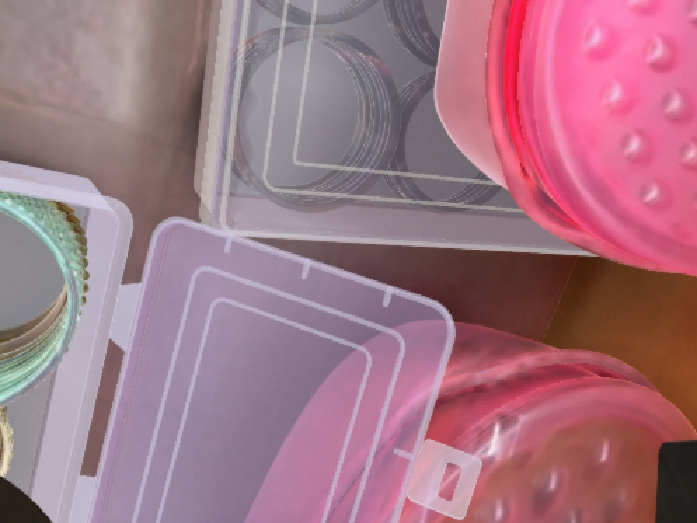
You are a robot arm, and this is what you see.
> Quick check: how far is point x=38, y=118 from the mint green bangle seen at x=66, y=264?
Looks like 8 cm.
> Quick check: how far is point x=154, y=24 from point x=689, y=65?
Looks like 19 cm.
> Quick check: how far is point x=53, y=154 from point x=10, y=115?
Looks like 2 cm.
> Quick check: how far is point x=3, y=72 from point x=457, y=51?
Looks like 16 cm.
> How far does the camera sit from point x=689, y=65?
Roughly 21 cm from the viewpoint.
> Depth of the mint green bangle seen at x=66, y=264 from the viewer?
About 22 cm.
